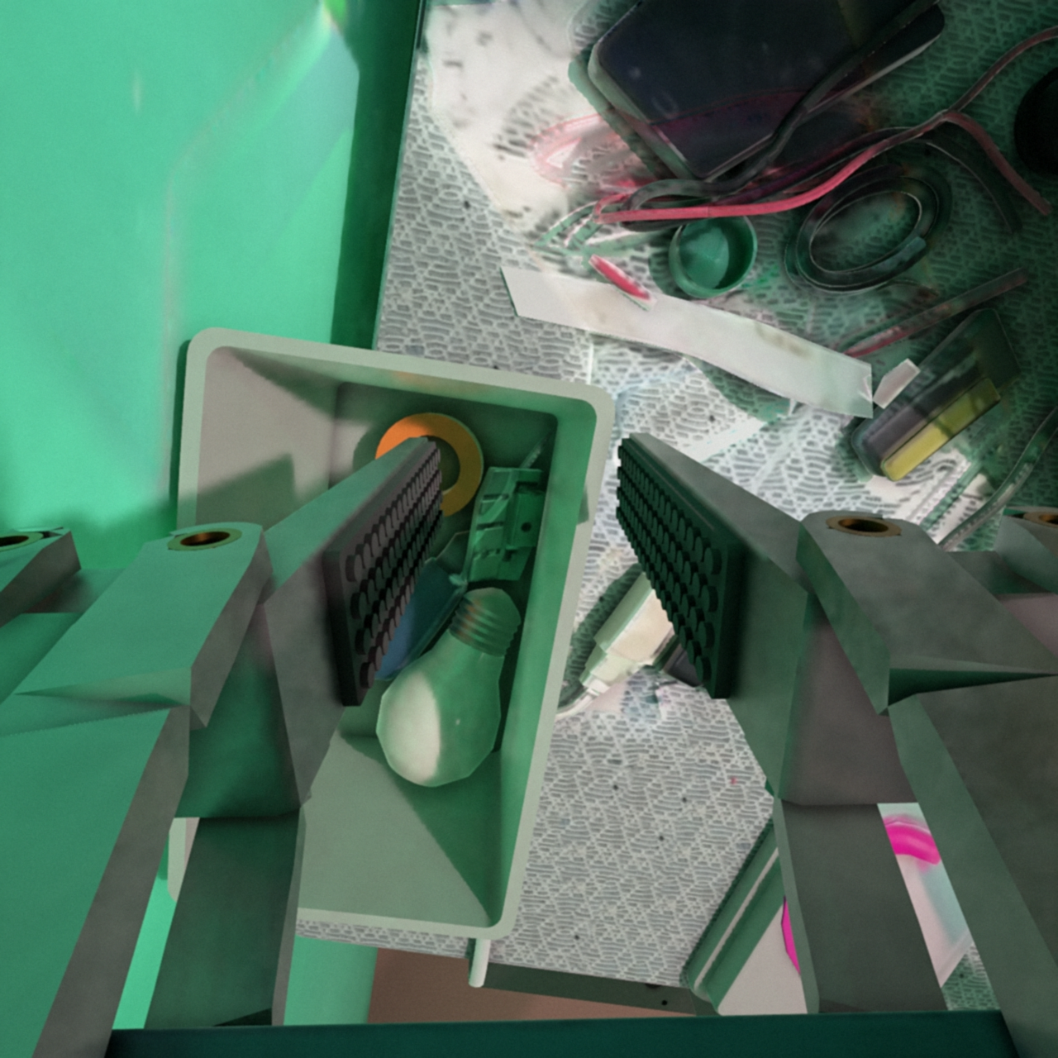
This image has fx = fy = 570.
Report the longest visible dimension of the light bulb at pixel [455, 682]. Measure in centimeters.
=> Approximately 7.3 centimeters.
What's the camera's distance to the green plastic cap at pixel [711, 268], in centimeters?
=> About 22.2 centimeters from the camera.
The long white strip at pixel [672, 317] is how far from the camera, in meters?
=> Looks like 0.224 meters.
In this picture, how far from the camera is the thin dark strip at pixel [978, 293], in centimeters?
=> It's 22.3 centimeters away.
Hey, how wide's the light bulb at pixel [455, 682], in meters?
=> That'd be about 0.040 meters.
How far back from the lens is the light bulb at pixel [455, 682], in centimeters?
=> Looks like 21.4 centimeters.
